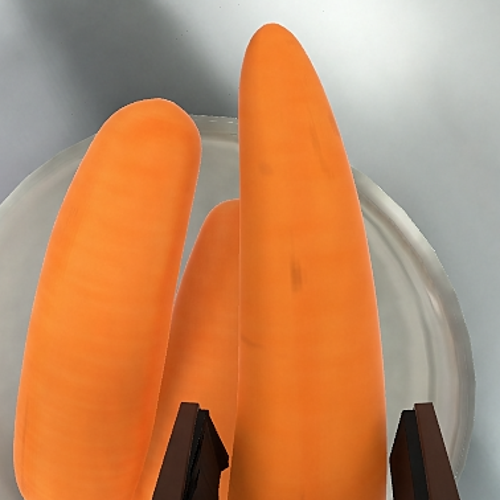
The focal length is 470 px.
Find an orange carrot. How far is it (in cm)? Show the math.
Location: (298, 327)
Edge pixels: (239, 320), (379, 325)
Span in pixels = sqrt((379 - 239)**2 + (325 - 320)**2) = 140 px
Real span ~ 3.1 cm
Depth = focal length * real span / span in pixels = 470 * 3.1 / 140 = 10.4 cm
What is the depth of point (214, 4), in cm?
20.2
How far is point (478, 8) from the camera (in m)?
0.202
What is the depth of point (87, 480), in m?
0.129
